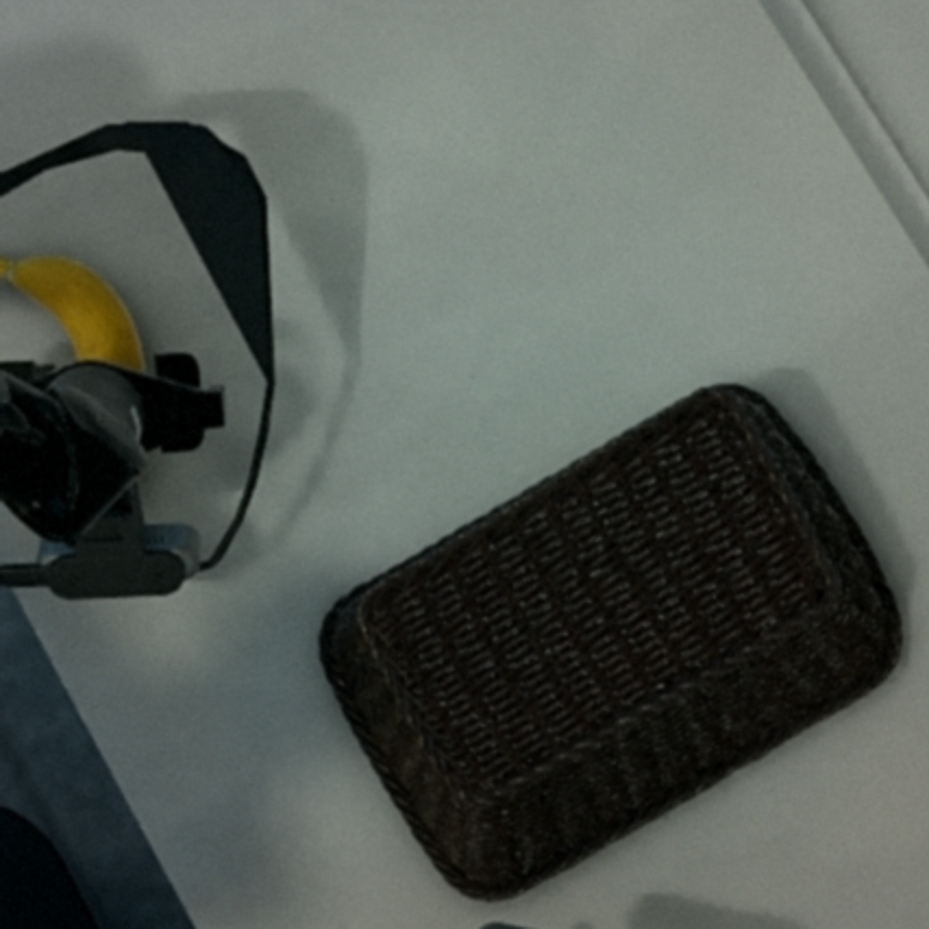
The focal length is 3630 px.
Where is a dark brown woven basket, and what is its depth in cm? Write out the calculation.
Pixel: (651, 766)
Endpoints: (378, 777), (846, 506)
Size in the image = sqrt((846 - 378)^2 + (777 - 506)^2) = 541 px
True size: about 30.0 cm
Depth = focal length * true size / size in the image = 3630 * 30.0 / 541 = 201.3 cm
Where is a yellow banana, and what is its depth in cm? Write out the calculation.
Pixel: (77, 312)
Endpoints: (62, 324), (106, 283)
Size in the image = sqrt((106 - 62)^2 + (324 - 283)^2) = 60 px
True size: about 3.4 cm
Depth = focal length * true size / size in the image = 3630 * 3.4 / 60 = 205.7 cm
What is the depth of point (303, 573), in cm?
205.9
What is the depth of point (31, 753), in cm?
280.3
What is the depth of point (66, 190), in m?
2.13
